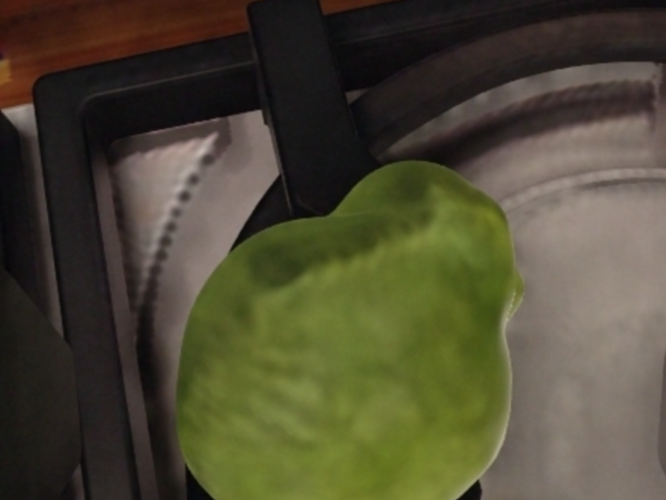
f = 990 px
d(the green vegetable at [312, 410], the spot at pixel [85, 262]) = 5.7 cm
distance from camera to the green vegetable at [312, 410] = 7.6 cm
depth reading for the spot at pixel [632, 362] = 11.7 cm
